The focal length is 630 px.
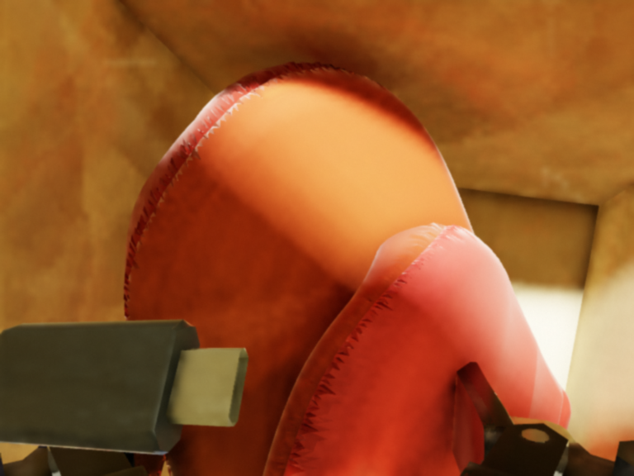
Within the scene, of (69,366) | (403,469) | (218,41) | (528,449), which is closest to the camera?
(69,366)

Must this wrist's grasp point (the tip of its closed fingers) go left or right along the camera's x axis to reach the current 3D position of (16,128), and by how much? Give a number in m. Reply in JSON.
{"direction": "left", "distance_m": 0.062}

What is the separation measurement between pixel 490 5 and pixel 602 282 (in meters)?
0.17

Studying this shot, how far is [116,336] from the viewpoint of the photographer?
0.234 ft

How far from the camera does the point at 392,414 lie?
12.9 centimetres

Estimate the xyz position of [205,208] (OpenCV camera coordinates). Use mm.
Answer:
(-25, -7, 140)

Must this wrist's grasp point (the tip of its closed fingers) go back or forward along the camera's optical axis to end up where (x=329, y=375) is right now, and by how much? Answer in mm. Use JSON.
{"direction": "back", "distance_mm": 50}

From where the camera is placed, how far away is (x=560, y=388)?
234 millimetres

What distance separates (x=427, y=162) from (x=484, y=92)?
0.093 feet

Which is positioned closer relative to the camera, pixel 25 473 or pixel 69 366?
pixel 69 366

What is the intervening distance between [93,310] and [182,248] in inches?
2.19

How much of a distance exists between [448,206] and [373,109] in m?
0.04

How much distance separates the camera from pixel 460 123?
0.20m

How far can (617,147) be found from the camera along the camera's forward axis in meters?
0.20

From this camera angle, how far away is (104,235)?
17.7 cm

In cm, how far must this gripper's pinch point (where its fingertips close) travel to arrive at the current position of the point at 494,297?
5.6

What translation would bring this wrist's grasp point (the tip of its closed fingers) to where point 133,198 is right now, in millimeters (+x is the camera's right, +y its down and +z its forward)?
(-53, -52, 18)

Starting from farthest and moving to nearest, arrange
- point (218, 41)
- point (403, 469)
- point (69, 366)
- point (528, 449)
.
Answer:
point (218, 41), point (403, 469), point (528, 449), point (69, 366)

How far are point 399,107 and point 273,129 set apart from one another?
0.03 m

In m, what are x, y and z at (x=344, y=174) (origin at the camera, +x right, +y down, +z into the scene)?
(0.007, -0.015, 0.151)

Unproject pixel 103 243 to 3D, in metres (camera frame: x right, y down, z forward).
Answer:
(-0.060, 0.002, 0.178)

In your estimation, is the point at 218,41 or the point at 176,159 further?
the point at 218,41

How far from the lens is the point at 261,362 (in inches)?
5.96

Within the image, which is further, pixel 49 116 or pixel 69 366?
pixel 49 116

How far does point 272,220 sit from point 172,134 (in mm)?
77

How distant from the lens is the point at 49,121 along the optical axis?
0.472 ft

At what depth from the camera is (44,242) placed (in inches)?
5.96
